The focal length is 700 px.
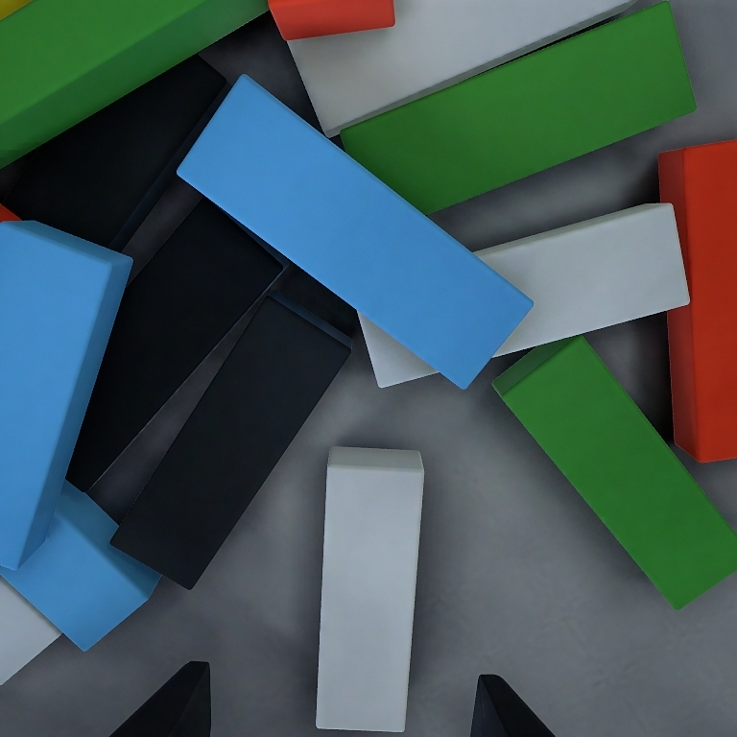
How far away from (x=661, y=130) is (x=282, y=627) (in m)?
0.111

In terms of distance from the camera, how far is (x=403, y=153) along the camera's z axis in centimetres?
10.5

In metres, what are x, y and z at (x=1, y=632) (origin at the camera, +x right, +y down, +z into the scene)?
(-0.064, 0.046, 0.123)

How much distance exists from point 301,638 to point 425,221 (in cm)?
8.4

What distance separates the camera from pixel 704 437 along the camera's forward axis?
11.6 cm

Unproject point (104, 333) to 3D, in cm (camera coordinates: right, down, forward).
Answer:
(-4.0, -0.5, 10.7)

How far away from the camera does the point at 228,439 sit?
0.378ft

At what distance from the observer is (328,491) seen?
0.387 ft

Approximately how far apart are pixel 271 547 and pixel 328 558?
16mm

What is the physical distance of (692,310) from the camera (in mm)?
112

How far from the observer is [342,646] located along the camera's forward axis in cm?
12.4

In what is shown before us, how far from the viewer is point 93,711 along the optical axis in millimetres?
139

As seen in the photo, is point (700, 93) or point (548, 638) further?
point (548, 638)

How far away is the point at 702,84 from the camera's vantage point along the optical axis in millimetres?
114

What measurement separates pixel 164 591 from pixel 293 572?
25 millimetres

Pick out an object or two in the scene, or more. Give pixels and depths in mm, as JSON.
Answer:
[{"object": "green block", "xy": [447, 139], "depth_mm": 105}, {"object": "blue block", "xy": [244, 173], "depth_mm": 96}, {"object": "white block", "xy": [363, 517], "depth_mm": 119}, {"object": "black block", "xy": [266, 395], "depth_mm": 114}]
